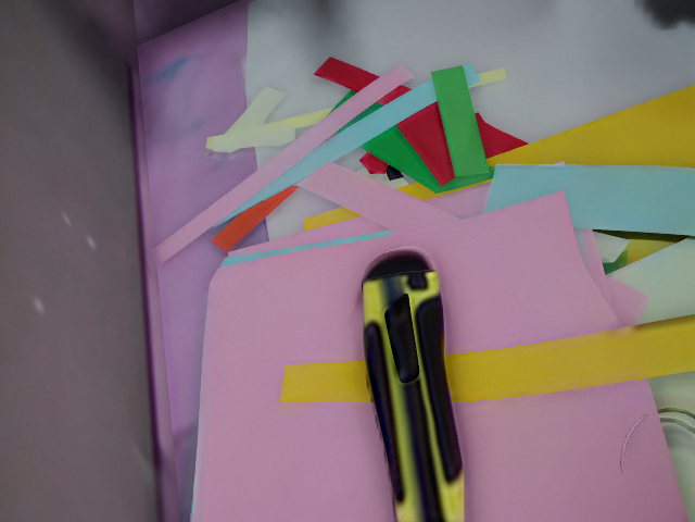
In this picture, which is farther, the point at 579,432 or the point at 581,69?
the point at 581,69

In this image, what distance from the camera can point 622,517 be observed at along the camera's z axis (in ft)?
0.887

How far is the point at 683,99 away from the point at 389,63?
0.188 m

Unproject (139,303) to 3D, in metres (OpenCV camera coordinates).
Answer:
(-0.129, 0.027, 0.411)

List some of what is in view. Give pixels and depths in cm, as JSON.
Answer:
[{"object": "light blue paper strip", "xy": [656, 202], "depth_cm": 33.8}, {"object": "yellow paper strip", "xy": [671, 344], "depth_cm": 29.8}, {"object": "light blue offcut", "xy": [315, 158], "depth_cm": 43.3}, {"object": "orange scrap", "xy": [244, 225], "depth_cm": 42.5}, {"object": "pink strip", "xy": [279, 169], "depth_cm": 43.6}]

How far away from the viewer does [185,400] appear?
379 mm

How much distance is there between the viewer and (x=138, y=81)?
555mm

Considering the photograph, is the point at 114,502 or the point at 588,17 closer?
the point at 114,502

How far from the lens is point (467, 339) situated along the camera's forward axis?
0.336m

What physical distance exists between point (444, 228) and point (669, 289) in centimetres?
11.8

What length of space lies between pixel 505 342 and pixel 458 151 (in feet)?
0.406

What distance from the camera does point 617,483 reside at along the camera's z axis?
278mm

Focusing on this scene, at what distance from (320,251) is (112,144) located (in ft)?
0.586

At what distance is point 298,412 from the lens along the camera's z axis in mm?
342

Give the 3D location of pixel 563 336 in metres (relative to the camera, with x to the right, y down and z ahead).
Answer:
(0.104, 0.036, 0.321)

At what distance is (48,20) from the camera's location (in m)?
0.432

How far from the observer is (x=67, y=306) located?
1.099ft
